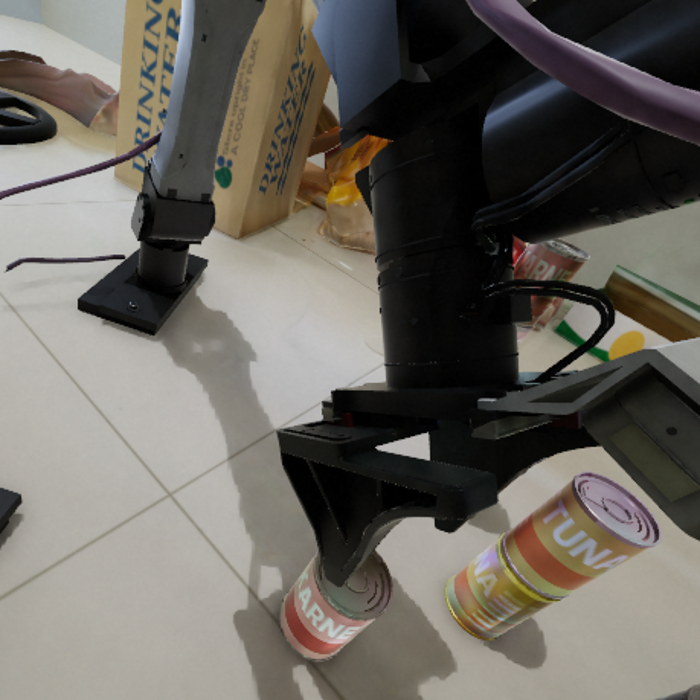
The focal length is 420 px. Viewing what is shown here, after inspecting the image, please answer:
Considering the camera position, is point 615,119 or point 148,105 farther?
point 148,105

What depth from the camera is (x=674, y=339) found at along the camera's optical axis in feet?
3.356

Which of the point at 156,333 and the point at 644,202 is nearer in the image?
the point at 644,202

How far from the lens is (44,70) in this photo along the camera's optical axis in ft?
3.438

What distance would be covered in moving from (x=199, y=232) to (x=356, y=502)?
1.350 ft

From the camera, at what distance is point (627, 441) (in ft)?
0.432

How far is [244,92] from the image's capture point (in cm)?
70.1

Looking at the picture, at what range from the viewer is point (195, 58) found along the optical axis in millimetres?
359

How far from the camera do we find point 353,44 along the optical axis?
18.8 cm

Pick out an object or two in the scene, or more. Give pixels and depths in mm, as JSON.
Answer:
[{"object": "small yellow label can", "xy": [468, 595], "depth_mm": 347}]

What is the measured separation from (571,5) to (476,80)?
0.119 feet

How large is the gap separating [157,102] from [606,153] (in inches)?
33.04

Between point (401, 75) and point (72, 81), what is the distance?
131.9 centimetres

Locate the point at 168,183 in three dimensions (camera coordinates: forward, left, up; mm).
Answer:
(424, 201, 172)

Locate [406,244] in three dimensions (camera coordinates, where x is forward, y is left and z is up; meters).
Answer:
(0.186, -0.018, 0.042)

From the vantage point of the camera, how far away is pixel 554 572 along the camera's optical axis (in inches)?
12.01

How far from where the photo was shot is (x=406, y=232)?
187mm

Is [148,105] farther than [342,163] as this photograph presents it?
No
